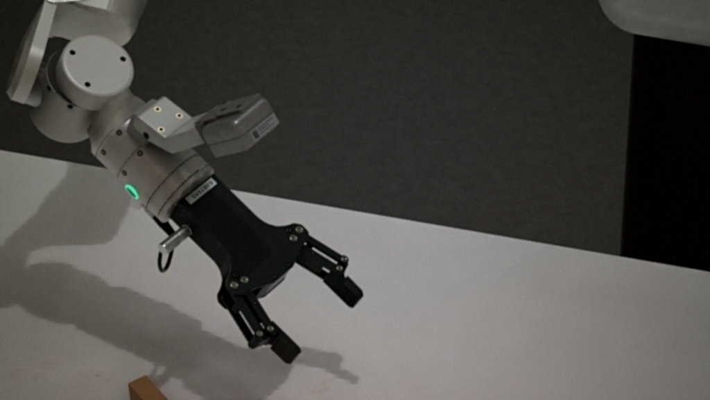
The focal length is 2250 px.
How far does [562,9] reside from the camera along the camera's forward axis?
355.7 cm

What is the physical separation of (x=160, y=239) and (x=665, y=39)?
1.536 ft

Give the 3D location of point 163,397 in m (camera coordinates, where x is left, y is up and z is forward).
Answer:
(0.148, -0.153, 1.747)

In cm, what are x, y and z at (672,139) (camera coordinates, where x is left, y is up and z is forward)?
(-28.0, 5.3, 198.2)

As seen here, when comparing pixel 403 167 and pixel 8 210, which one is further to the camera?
pixel 403 167

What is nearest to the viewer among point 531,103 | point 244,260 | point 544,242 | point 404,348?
point 244,260

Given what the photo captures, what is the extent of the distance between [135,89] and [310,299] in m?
1.60

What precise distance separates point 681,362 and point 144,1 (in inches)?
20.43

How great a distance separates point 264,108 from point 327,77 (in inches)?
70.91

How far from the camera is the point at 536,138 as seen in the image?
10.795 feet

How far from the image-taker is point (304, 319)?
1859 millimetres

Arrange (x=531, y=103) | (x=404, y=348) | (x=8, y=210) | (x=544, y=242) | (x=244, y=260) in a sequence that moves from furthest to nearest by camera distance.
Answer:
(x=531, y=103) > (x=544, y=242) > (x=8, y=210) > (x=404, y=348) > (x=244, y=260)

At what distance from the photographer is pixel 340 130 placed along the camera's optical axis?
3326mm

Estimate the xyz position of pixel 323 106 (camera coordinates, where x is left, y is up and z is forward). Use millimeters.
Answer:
(47, 140, 3376)

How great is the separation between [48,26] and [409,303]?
380 millimetres

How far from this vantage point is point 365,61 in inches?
136.43

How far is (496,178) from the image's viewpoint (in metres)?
3.22

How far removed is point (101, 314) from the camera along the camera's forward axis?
1.87 meters

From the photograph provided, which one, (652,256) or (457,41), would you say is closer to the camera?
(652,256)

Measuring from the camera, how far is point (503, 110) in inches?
131.82

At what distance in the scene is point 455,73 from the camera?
3429mm

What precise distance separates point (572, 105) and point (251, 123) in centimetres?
177.1

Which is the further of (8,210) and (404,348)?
(8,210)
